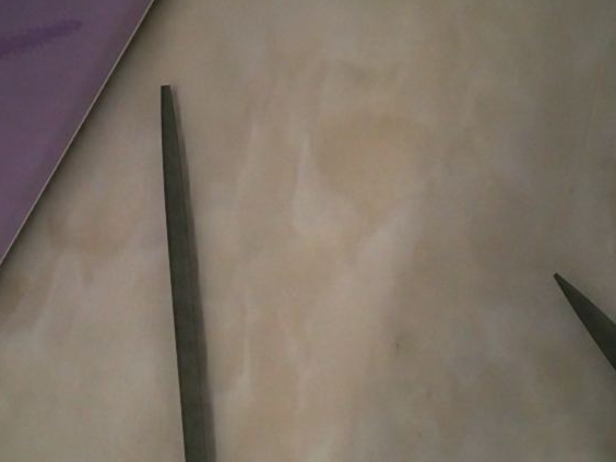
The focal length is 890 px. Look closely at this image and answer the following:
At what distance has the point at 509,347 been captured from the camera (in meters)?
0.180

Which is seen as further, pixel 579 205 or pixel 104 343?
pixel 104 343

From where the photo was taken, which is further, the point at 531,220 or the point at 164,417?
the point at 164,417

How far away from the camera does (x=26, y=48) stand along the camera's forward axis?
0.173 meters

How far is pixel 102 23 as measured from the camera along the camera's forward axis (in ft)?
0.622

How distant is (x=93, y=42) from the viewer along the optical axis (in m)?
0.191

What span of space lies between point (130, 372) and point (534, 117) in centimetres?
10.8

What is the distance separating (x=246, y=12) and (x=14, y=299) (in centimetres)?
9.1

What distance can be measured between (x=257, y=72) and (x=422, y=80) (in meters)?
0.037

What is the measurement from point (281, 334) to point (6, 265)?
7.5cm

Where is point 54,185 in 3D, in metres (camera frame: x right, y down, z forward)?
(-0.062, -0.011, 0.215)

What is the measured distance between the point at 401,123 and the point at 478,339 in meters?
0.047

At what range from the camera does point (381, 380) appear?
189 millimetres

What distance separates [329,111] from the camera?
19.1 centimetres

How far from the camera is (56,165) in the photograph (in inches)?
8.27

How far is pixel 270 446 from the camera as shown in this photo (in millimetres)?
198

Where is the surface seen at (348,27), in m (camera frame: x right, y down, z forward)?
(0.009, -0.043, 0.189)

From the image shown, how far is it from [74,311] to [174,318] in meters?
0.030

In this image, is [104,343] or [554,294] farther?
[104,343]

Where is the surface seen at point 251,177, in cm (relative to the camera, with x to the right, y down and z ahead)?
(-1.3, -1.2, 19.8)

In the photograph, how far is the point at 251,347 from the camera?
0.199m
